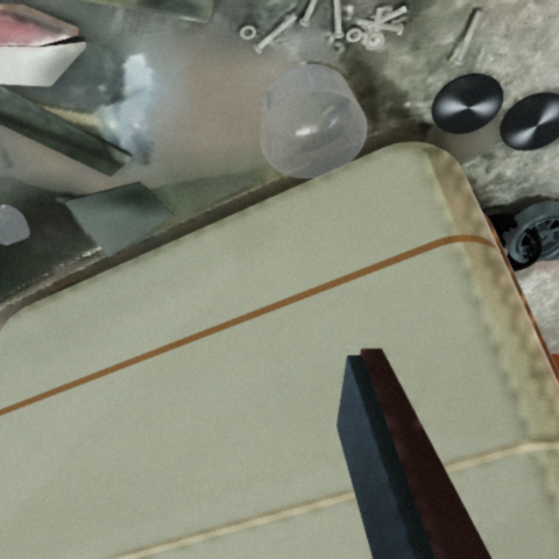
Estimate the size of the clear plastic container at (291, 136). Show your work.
Physical size ≈ 7.4 cm
Opposite edges: (313, 64), (313, 178)
Apparent size = 178 - 64 = 114 px
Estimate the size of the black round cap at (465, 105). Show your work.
Physical size ≈ 4.6 cm
Opposite edges: (441, 129), (493, 78)
Apparent size = √((493 - 441)² + (129 - 78)²) = 73 px
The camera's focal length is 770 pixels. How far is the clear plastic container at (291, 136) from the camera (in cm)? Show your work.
Depth = focal length · physical size / apparent size = 770 · 7.4 / 114 = 50.0 cm
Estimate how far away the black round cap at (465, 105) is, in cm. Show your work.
Depth = focal length · physical size / apparent size = 770 · 4.6 / 73 = 48.5 cm
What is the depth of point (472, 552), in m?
0.113
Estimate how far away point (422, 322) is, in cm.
42.2
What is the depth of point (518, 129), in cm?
53.3
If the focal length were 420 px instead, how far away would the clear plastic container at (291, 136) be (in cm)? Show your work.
Depth = focal length · physical size / apparent size = 420 · 7.4 / 114 = 27.3 cm
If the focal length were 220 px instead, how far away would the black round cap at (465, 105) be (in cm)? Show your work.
Depth = focal length · physical size / apparent size = 220 · 4.6 / 73 = 13.9 cm
